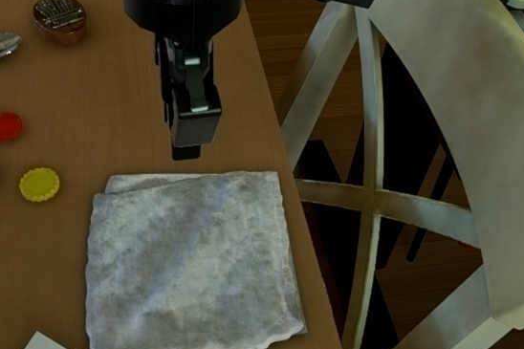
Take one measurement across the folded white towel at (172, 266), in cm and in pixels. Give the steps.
Real size ≈ 15.9 cm
Edge pixels: (86, 280), (290, 249)
Size in the image = √((290 − 86)² + (280 − 249)²) = 206 px
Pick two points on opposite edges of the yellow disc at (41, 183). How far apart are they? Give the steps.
Real size ≈ 3.2 cm
Edge pixels: (20, 188), (59, 180)
Size in the image = √((59 − 20)² + (188 − 180)²) = 40 px
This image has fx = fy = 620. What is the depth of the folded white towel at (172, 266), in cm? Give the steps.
Distance = focal length × real size / size in the image = 620 × 15.9 / 206 = 47.9 cm
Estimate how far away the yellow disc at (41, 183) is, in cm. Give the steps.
Distance = focal length × real size / size in the image = 620 × 3.2 / 40 = 49.6 cm
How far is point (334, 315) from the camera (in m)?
1.257
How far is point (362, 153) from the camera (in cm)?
103.1
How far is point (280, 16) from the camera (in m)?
1.900
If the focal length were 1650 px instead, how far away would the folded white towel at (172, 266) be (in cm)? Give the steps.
Distance = focal length × real size / size in the image = 1650 × 15.9 / 206 = 127.4 cm
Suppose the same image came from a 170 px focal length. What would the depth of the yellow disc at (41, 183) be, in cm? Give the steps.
Distance = focal length × real size / size in the image = 170 × 3.2 / 40 = 13.6 cm
